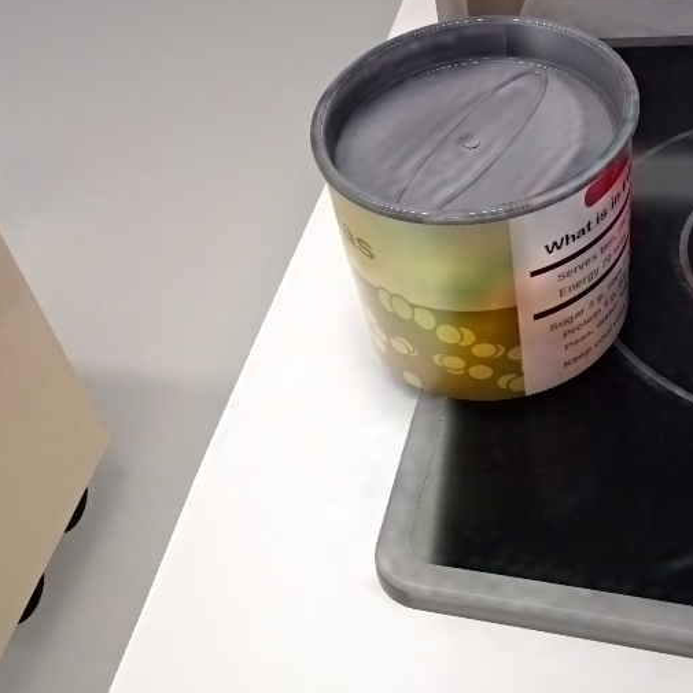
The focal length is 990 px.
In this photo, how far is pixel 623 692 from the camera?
0.586ft

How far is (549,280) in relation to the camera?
19.5 cm

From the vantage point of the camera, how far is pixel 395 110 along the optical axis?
218 millimetres

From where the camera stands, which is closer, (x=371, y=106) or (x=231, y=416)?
(x=371, y=106)

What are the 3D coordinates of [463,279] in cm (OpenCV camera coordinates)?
(2.2, -1.3, 19.2)

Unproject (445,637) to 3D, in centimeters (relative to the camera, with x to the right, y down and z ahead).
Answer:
(1.9, 5.7, 19.2)

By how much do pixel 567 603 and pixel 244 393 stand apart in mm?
97

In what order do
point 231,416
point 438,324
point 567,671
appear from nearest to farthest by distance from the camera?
1. point 567,671
2. point 438,324
3. point 231,416

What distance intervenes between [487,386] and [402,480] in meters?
0.028

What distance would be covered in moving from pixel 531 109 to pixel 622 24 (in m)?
0.129

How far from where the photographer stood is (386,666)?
0.625 feet

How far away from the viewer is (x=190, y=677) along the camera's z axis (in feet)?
0.646

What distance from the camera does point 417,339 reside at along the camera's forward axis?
0.211 meters

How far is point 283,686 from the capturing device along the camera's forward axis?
192mm

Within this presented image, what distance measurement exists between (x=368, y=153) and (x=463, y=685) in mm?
108

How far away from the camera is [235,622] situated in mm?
203

